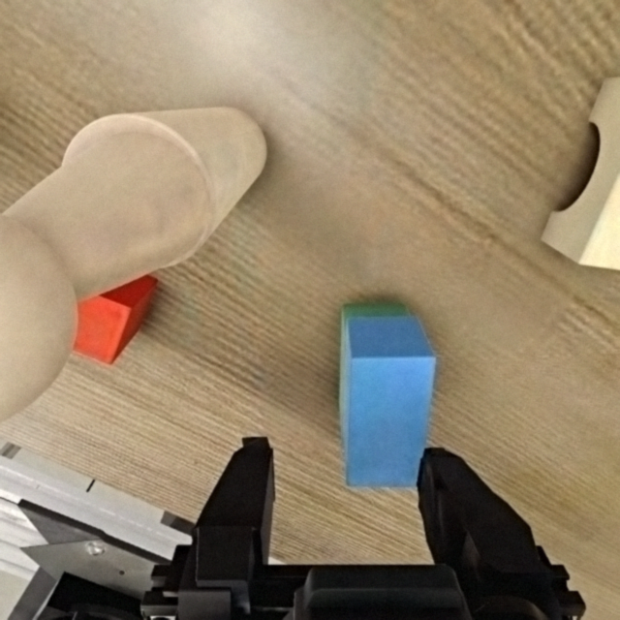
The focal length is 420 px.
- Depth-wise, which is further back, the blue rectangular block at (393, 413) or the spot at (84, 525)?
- The spot at (84, 525) sits farther back.
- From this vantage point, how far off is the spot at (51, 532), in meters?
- It's about 0.256 metres away.
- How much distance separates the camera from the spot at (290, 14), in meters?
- That's 0.142 metres.
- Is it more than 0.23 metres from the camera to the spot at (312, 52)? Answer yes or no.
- No.
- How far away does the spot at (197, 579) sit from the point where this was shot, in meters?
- The camera is 0.089 metres from the spot at (197, 579).
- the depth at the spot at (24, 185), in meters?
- About 0.169 metres from the camera.
